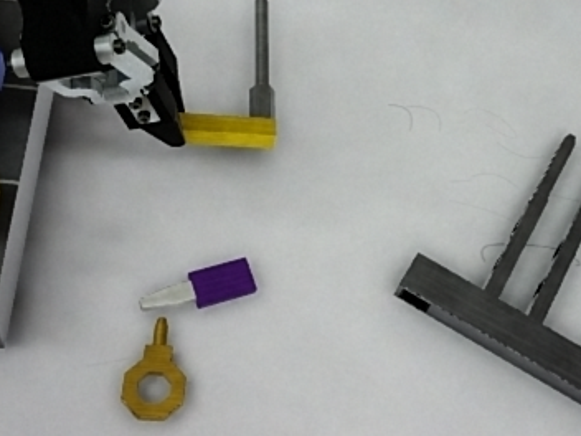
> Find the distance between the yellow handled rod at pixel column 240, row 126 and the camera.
46.8 centimetres
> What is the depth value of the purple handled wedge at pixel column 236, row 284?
46.5 centimetres
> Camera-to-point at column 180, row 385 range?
44.1 centimetres
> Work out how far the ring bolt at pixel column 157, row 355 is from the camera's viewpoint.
44.5 centimetres
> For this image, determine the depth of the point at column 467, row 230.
49.9 centimetres
